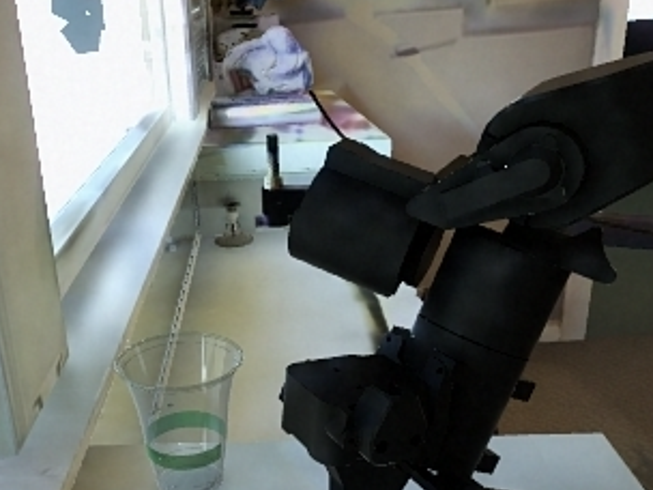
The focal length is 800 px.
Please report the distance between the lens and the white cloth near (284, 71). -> Approximately 212.3 centimeters.
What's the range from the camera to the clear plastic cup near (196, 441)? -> Approximately 56.9 centimeters.
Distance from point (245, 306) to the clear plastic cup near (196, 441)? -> Approximately 94.4 centimeters.
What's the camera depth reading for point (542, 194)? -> Approximately 34.5 centimeters.
